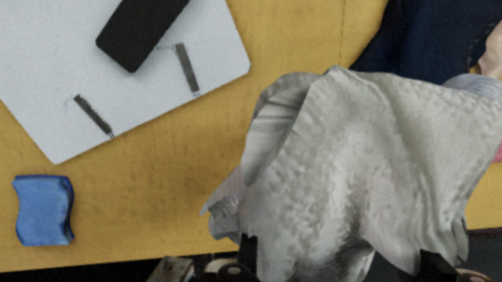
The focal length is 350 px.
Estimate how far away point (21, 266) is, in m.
0.570
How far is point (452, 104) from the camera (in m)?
0.140
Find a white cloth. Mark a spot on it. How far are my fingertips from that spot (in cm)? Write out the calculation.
Where the fingertips would meet: at (324, 243), depth ≈ 16.9 cm
White cloth: at (327, 173), depth ≈ 15.0 cm
Ahead = object depth - fingertip depth = 15.0 - 16.9 = -1.9 cm
Right of the fingertips ≈ -0.4 cm
Down from the fingertips ≈ -3.3 cm
Distance = √(ahead² + right² + down²) = √((-1.9)² + (-0.4)² + (-3.3)²) = 3.8 cm
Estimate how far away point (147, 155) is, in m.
0.493
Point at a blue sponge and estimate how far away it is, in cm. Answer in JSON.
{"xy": [38, 218], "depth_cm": 50.2}
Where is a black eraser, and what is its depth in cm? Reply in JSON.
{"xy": [135, 22], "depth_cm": 38.0}
